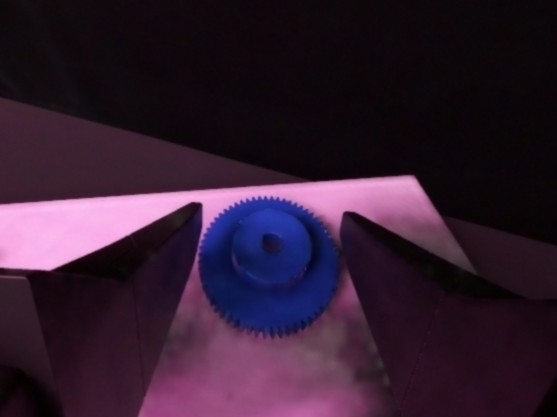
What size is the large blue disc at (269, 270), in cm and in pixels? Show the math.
True size ≈ 6.1 cm
Opposite edges: (258, 199), (281, 338)
Apparent size = √((281 - 258)² + (338 - 199)²) = 141 px
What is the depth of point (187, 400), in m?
0.099
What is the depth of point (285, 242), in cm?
11.8
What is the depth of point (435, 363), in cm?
5.9
